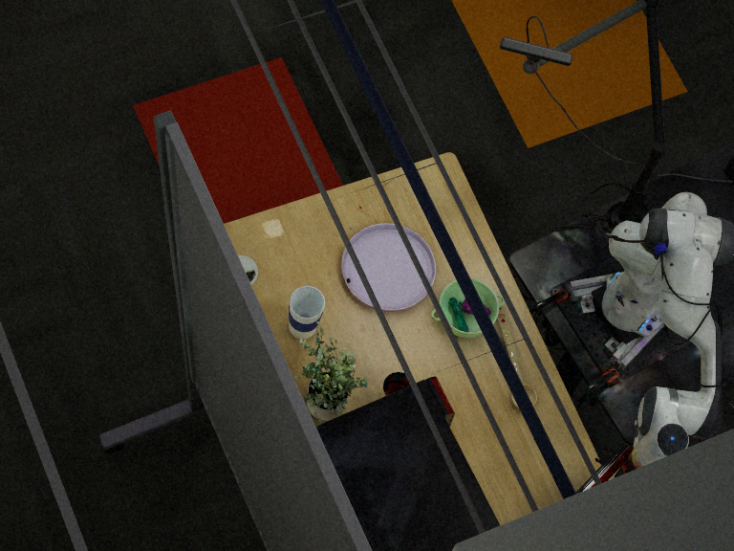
- Please report the distance between the lens and the green plant @ (323, 407).
1. 4.2 ft
2. 7.7 ft
3. 13.9 ft
4. 25.1 ft
- 3. 13.9 ft
- Depth estimate for the white cup @ (304, 304), please.
1. 27.8 ft
2. 14.3 ft
- 2. 14.3 ft
- Say which is more distant from the camera: pixel (292, 439) or pixel (118, 393).
1. pixel (118, 393)
2. pixel (292, 439)
- 1. pixel (118, 393)
- Given pixel (301, 435) and pixel (403, 328), return the one closer to the camera.
1. pixel (301, 435)
2. pixel (403, 328)
- 1. pixel (301, 435)
- Quick one: depth of pixel (141, 246)?
1. 17.6 ft
2. 28.4 ft
- 1. 17.6 ft
- Which is nearer in depth, pixel (698, 271) or pixel (328, 258)?
1. pixel (698, 271)
2. pixel (328, 258)
- 1. pixel (698, 271)
